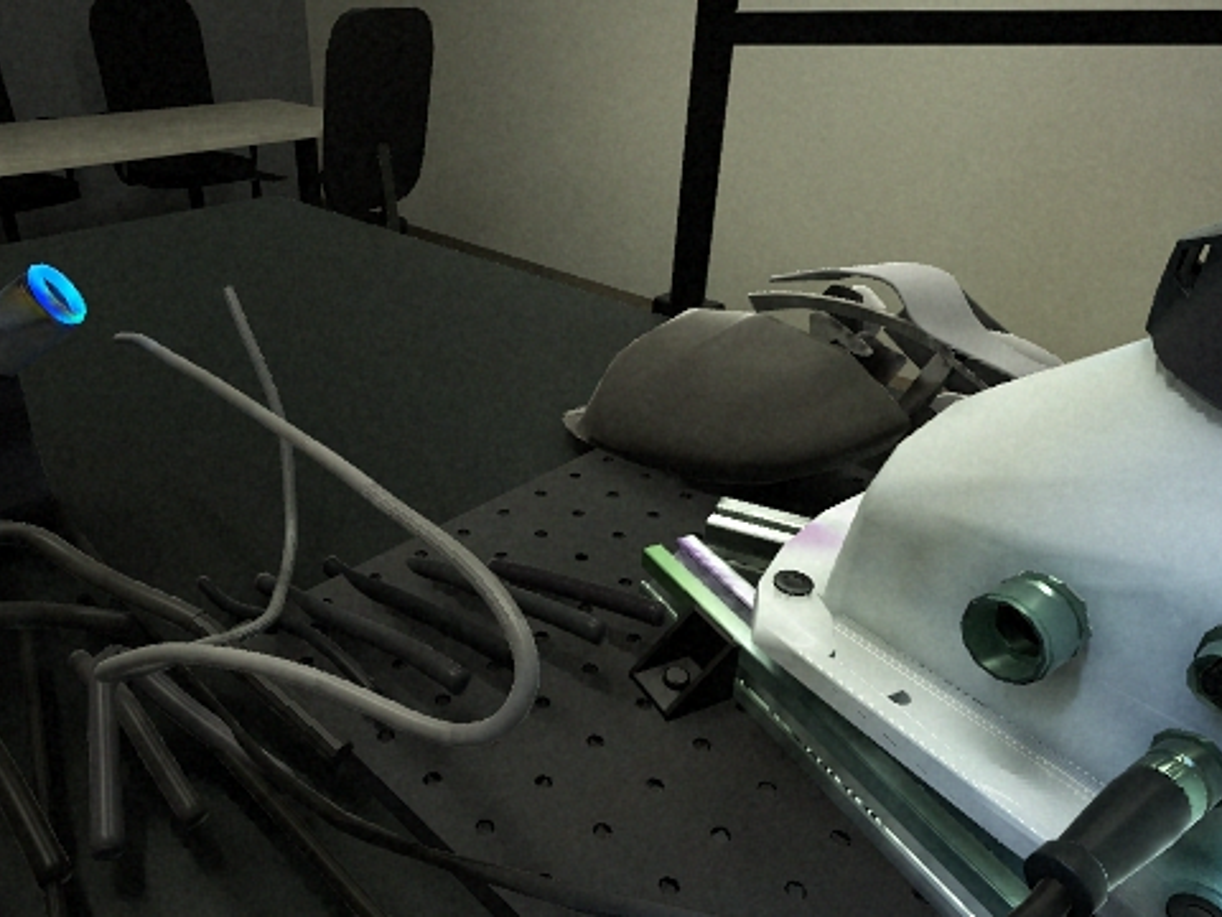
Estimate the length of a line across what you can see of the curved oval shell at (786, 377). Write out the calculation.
Actual size ≈ 22.4 cm
Opposite edges: (575, 433), (997, 322)
Size in the image = √((997 - 575)² + (433 - 322)²) = 436 px
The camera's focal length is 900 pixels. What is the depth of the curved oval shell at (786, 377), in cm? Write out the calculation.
Distance = focal length · actual size / size in the image = 900 · 22.4 / 436 = 46.2 cm
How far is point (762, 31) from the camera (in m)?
0.599
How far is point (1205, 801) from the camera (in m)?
0.184
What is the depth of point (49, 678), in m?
0.351
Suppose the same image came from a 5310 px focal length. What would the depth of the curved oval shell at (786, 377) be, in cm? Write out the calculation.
Distance = focal length · actual size / size in the image = 5310 · 22.4 / 436 = 272.8 cm
